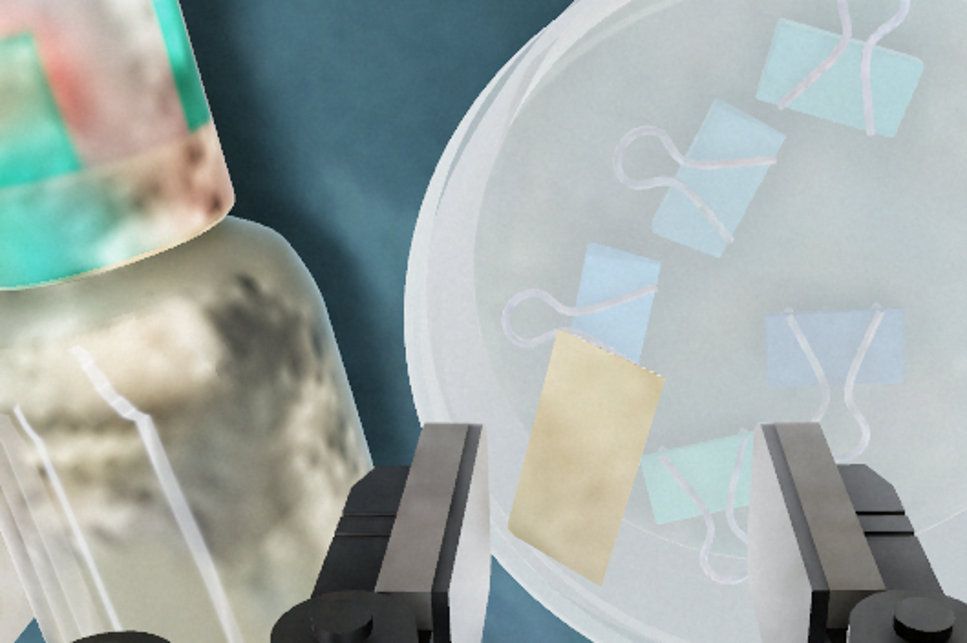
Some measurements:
If the end effector wanted to touch the surface at (582, 404), how should it shift along each of its own axes in cm? Roughly is fine.
Answer:
left by 0 centimeters / up by 0 centimeters / forward by 3 centimeters
To center the gripper on the surface at (97, 559), go left or right?
A) left
B) right
Answer:
A) left
Report the surface at (97, 559)'s offset above or below the gripper's aim line in the gripper's own frame.
A) down by 3 centimeters
B) up by 3 centimeters
Answer:
A) down by 3 centimeters
how much further does the gripper need to advance to be level with the surface at (97, 559)
A) 7 centimeters
B) 4 centimeters
Answer:
B) 4 centimeters
